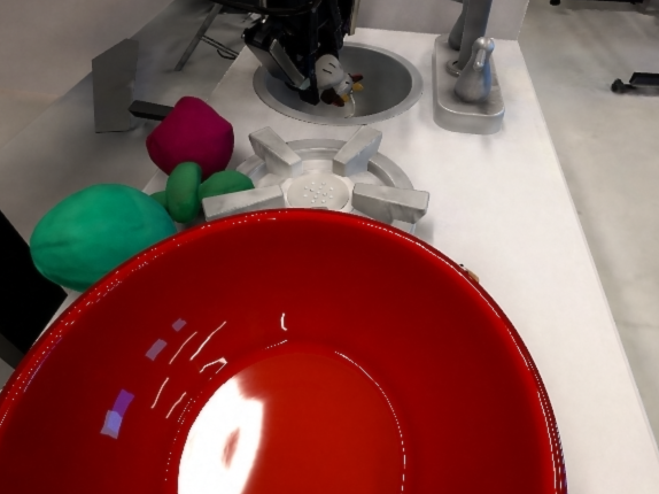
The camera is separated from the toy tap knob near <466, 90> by 33.3 centimetres.
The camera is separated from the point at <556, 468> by 11.3 centimetres.
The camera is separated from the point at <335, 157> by 28.3 centimetres.
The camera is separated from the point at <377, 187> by 26.4 centimetres.
